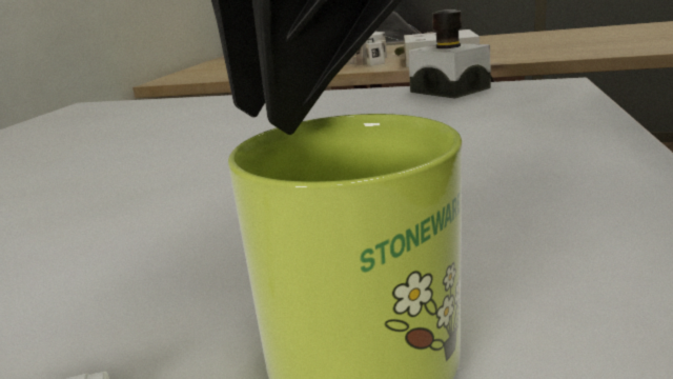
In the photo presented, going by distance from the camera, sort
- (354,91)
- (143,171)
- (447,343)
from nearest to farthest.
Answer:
(447,343)
(143,171)
(354,91)

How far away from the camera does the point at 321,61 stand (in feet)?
0.680

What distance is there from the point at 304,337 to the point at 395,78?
1048mm

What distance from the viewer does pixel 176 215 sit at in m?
0.393

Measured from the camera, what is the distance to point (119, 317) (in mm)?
273

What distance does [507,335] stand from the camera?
231 millimetres

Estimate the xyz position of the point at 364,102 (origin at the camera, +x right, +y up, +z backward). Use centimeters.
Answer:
(3.7, 11.4, -69.1)

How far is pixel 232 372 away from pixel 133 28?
136.2cm

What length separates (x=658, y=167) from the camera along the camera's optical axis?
1.287 feet

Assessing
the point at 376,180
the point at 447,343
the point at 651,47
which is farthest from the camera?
the point at 651,47

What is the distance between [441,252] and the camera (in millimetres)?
179

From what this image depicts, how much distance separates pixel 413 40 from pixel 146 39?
73.9 centimetres

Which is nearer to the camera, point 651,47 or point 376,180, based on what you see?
point 376,180

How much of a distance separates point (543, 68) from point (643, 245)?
2.937ft

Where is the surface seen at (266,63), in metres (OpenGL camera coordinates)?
(-0.026, 0.047, -0.196)

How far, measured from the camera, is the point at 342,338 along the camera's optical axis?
17.8 centimetres

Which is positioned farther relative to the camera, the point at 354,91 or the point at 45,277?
the point at 354,91

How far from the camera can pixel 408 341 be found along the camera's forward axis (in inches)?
7.17

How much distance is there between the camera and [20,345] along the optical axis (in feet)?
0.844

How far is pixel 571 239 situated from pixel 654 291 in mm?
59

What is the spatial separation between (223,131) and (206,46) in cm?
120.2

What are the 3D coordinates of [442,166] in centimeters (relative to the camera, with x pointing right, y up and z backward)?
(3.4, 0.7, -16.8)

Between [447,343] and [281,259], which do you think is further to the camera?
[447,343]
